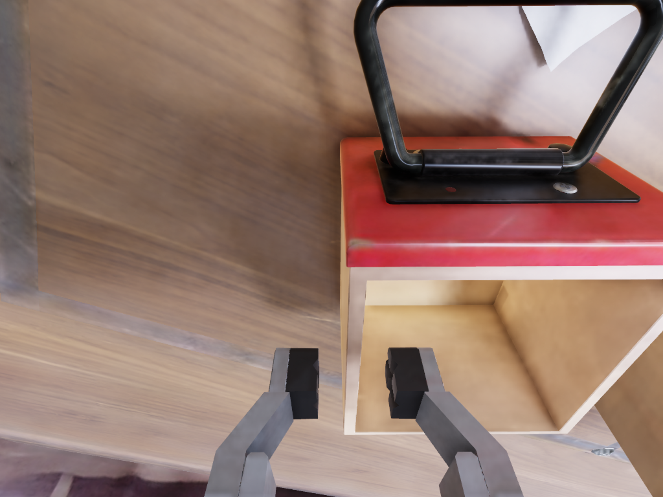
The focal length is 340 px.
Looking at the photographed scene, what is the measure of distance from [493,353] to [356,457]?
276mm

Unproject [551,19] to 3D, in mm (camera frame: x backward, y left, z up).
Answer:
(-134, -88, 91)

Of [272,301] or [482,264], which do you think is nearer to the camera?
[482,264]

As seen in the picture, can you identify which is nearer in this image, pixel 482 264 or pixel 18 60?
pixel 482 264

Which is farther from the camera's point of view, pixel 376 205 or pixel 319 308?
pixel 319 308

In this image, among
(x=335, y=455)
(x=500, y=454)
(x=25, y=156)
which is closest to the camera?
(x=500, y=454)

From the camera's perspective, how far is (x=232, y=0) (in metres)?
0.132

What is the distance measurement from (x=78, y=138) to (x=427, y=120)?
171 mm

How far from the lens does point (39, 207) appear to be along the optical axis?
0.621ft

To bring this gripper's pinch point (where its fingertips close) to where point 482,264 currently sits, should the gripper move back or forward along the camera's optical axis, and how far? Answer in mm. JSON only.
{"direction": "back", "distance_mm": 20}

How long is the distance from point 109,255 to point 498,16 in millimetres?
241

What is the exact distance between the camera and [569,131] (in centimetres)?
16.4

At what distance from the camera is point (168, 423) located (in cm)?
34.6

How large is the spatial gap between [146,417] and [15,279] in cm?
18.9

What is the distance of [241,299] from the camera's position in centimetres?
23.5

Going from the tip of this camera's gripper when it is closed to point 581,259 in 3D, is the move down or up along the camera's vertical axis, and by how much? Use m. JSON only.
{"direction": "up", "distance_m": 0.035}

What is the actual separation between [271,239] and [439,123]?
112 millimetres

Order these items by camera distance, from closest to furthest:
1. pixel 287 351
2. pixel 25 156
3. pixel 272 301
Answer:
pixel 287 351 < pixel 25 156 < pixel 272 301

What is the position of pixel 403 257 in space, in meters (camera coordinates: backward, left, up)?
(-0.099, -0.021, -0.003)

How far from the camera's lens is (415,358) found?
0.109m

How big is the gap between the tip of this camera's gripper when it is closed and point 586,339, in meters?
0.110

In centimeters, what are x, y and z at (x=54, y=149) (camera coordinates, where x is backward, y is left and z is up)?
(-16.9, 14.0, 5.0)

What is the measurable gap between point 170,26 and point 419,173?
11.8 centimetres

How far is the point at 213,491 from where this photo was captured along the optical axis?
7.9 centimetres

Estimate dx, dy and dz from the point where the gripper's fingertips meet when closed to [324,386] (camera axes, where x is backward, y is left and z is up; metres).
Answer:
(-0.183, 0.014, -0.087)

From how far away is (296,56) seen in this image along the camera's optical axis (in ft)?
0.474

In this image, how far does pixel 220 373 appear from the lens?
290 millimetres
